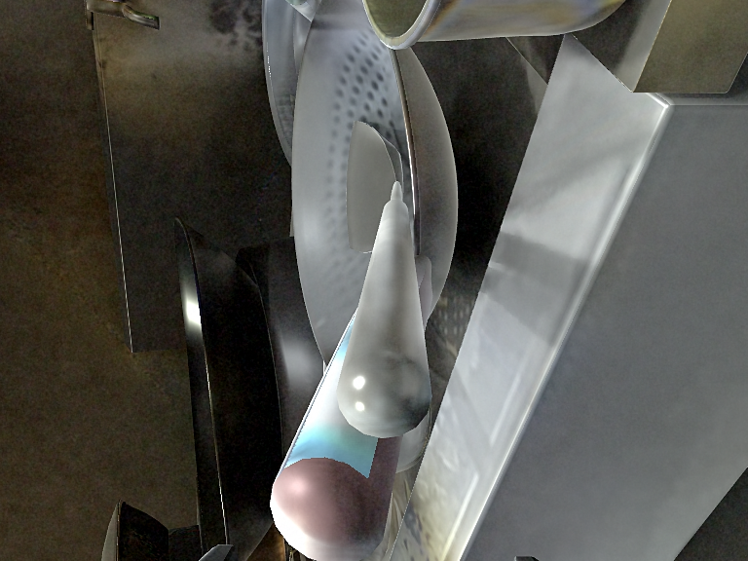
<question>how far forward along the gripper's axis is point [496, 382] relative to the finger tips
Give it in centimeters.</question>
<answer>27.4 centimeters.</answer>
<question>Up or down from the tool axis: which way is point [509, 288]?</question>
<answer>Down.</answer>
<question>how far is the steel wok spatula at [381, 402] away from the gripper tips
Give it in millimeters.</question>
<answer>50 millimeters.</answer>
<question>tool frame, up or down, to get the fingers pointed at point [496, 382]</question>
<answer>Down.</answer>
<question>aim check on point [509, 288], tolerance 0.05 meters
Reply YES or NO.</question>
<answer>NO.</answer>
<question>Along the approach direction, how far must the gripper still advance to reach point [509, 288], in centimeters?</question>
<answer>26.9 centimeters.</answer>
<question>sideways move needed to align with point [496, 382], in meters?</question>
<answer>Right 0.060 meters.</answer>
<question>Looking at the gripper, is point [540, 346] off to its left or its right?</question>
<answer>Right.</answer>
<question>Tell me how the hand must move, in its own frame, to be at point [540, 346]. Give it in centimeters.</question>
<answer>Right 7.5 centimeters; down 8.2 centimeters; forward 24.3 centimeters.</answer>
